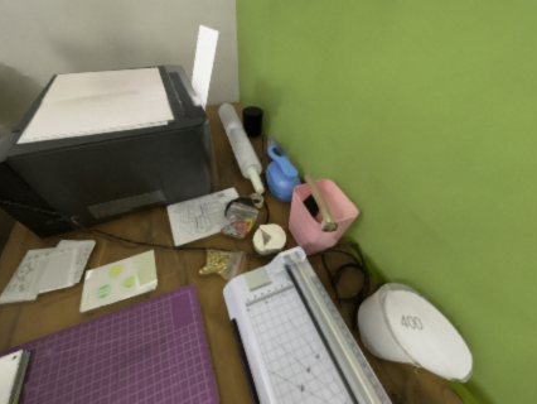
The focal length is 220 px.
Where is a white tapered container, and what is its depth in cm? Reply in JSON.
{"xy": [396, 337], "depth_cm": 22.6}
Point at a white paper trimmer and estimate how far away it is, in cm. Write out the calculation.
Pixel: (299, 346)
Edges: (246, 379), (343, 322)
Size in pixels = √((343 - 246)² + (379 - 322)²) = 113 px
Physical size ≈ 13.4 cm
Distance from the camera = focal length · physical size / size in pixels = 220 · 13.4 / 113 = 26.1 cm
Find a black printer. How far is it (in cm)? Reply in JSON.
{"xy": [109, 183], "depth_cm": 38.5}
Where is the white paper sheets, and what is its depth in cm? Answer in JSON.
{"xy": [92, 90], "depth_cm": 45.2}
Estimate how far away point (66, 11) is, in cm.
55.1
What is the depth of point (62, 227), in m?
0.405
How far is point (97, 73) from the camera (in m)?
0.517
